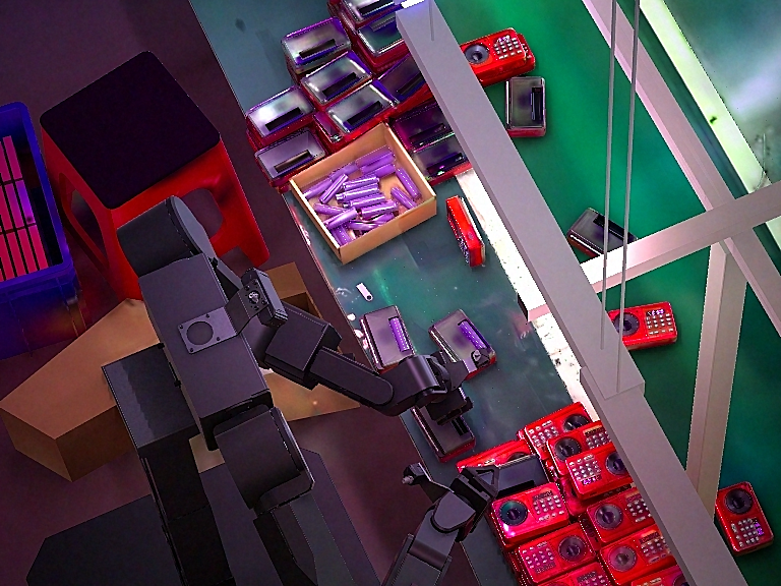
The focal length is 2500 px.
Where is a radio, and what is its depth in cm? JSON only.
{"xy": [300, 57], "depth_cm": 450.1}
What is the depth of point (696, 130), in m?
4.540
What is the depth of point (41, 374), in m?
4.973
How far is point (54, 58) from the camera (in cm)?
558.8
